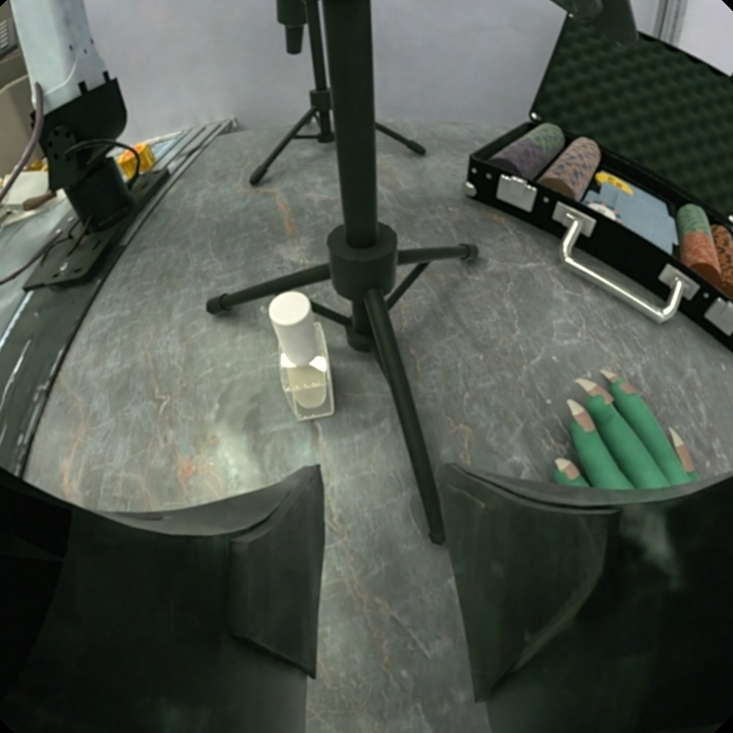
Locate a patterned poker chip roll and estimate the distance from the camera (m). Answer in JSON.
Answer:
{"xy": [544, 135], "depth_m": 0.281}

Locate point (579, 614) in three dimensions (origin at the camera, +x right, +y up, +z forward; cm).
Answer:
(2.5, -2.9, 2.8)

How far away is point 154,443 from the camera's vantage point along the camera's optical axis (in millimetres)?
162

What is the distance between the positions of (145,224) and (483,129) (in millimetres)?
439

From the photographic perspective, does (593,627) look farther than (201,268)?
No

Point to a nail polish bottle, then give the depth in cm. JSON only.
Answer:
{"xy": [315, 388], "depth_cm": 14.5}

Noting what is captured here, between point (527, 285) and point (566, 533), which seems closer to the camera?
point (566, 533)

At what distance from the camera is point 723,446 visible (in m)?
0.143

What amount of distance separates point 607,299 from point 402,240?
0.159 meters

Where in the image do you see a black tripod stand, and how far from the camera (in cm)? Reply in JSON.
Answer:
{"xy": [367, 239], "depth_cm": 12.3}

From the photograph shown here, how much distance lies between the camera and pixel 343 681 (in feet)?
0.337

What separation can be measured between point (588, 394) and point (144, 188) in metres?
0.456

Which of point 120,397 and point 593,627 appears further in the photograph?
point 120,397

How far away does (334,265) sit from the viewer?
0.427ft

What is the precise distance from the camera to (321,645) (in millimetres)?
112

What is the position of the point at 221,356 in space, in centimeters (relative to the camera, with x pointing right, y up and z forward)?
(-8.4, 0.6, 19.2)

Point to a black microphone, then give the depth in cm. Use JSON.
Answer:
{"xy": [288, 0], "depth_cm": 23.2}

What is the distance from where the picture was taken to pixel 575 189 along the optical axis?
0.222 metres

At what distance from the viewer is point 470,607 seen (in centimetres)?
6.4

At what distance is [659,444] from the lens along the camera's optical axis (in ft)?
0.429

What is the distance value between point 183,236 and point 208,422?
0.187 m

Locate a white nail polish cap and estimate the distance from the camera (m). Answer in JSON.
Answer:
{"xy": [291, 326], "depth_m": 0.121}
